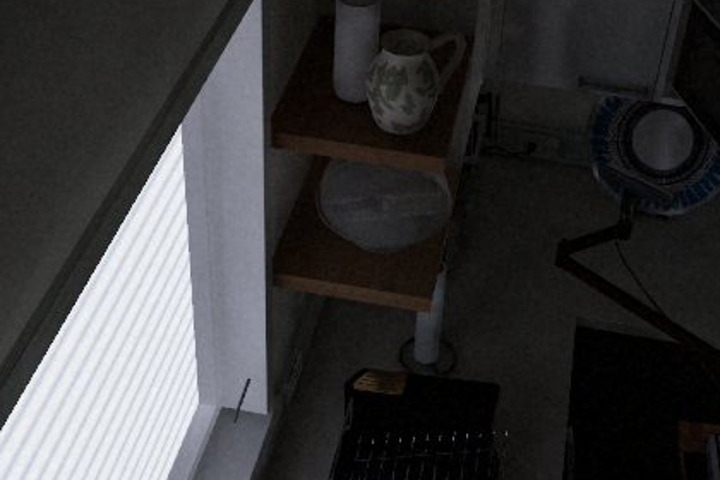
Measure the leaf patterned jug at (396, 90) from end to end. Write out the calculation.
Actual size ≈ 18.5 cm
Edges: (378, 124), (427, 36)
Size in pixels = √((427 − 378)² + (124 − 36)²) = 101 px
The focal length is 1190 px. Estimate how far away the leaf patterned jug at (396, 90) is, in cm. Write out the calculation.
Depth = focal length × actual size / size in pixels = 1190 × 18.5 / 101 = 218.0 cm
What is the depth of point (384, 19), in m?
2.46
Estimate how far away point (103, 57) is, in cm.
132.9
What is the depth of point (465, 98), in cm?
253.9
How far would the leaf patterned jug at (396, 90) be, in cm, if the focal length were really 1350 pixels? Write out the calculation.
Depth = focal length × actual size / size in pixels = 1350 × 18.5 / 101 = 247.3 cm
